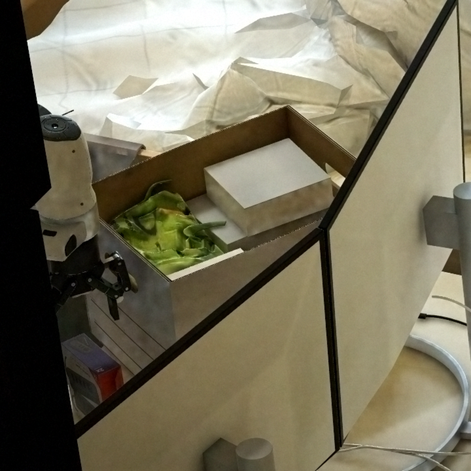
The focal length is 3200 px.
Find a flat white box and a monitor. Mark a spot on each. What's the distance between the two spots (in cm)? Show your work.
Flat white box: at (274, 180), depth: about 492.4 cm
Monitor: at (429, 209), depth: about 448.1 cm
Difference across the image: about 22.3 cm
Depth difference = 492.4 - 448.1 = 44.3 cm
Distance = sqrt(difference across the image^2 + depth difference^2) = sqrt(22.3^2 + 44.3^2) = 49.6 cm
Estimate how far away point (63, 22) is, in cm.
637.1
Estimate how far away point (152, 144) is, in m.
5.783
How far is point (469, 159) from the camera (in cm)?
587.4
